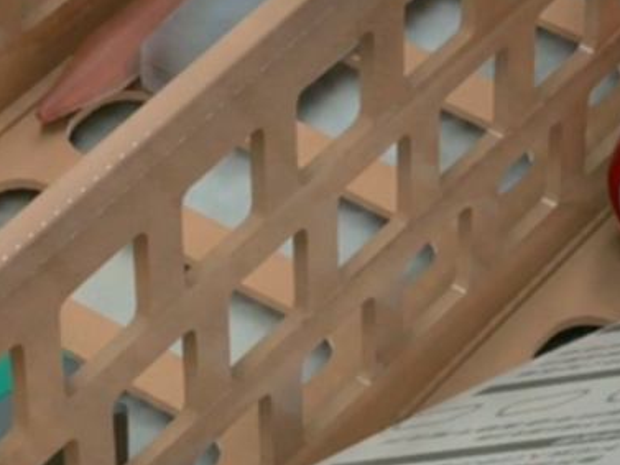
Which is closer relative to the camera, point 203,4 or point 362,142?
point 362,142

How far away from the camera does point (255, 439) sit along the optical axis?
458mm

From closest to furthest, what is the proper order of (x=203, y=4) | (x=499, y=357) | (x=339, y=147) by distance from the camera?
(x=339, y=147) → (x=499, y=357) → (x=203, y=4)

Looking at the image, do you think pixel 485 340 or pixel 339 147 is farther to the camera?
pixel 485 340

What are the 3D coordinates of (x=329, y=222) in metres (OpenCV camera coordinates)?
(0.002, -0.001, 0.419)

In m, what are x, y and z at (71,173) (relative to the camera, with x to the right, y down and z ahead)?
(-0.025, -0.006, 0.371)

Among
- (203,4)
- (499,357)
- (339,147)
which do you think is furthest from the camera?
(203,4)

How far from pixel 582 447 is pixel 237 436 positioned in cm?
9.1

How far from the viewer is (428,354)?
18.08 inches

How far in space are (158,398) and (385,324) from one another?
3.7 cm

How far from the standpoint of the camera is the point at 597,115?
503 mm

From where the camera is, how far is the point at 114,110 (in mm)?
514

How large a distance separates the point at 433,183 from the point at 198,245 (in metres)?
0.057

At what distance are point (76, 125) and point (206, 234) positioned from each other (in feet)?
0.116

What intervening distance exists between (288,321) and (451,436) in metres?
0.029

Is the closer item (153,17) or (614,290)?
(614,290)

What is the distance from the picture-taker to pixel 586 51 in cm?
46.0

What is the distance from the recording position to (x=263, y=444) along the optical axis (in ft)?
1.418

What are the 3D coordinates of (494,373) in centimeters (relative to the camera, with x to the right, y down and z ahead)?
(2.4, 1.9, 46.6)

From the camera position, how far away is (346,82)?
1.697 ft

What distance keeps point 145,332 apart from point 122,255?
0.098m

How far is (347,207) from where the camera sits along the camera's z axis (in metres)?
0.497

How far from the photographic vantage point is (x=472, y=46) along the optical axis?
0.432 meters
